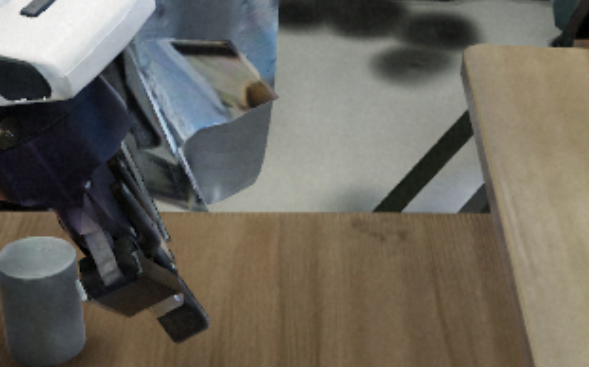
- Estimate the distance that separates the grey cylinder at (x=57, y=337) and the spot at pixel (x=440, y=192). Use centimetres. Round it.
- Around 162 cm
- Pick the farther one: the spot at pixel (x=391, y=269) or the spot at pixel (x=334, y=101).
- The spot at pixel (x=334, y=101)
- How far do you reckon the spot at pixel (x=391, y=269) is from the spot at pixel (x=78, y=19) in centimetres? Round it.
- Around 35 cm
- Estimate how far from the lens the spot at pixel (x=440, y=192) is. Use centimetres. Round it.
- Around 230 cm
- Straight-line distance, the spot at pixel (x=137, y=220) to the spot at pixel (x=345, y=328) in centimetres? Round it.
- Around 18 cm
